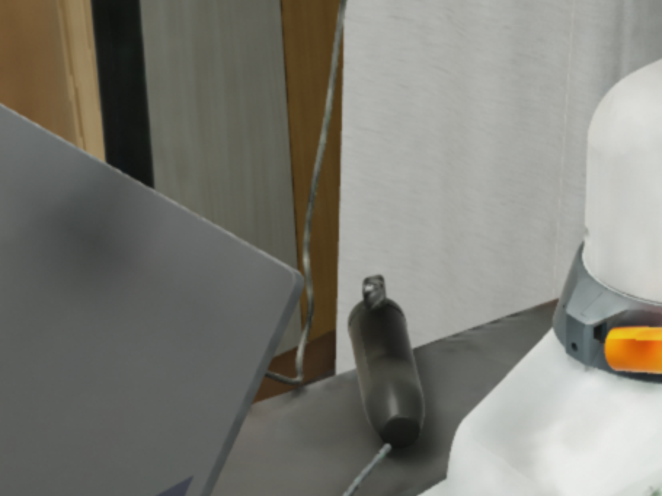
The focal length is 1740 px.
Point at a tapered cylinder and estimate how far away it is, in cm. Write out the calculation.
Pixel: (384, 346)
Edges: (356, 368), (414, 356)
Span in the image = sqrt((414 - 356)^2 + (368 - 356)^2) = 59 px
Real span ≈ 3.9 cm
Distance = focal length * real span / span in the image = 1740 * 3.9 / 59 = 115.0 cm
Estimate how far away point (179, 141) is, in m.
2.432
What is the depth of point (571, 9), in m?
1.484
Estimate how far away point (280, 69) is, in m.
2.513
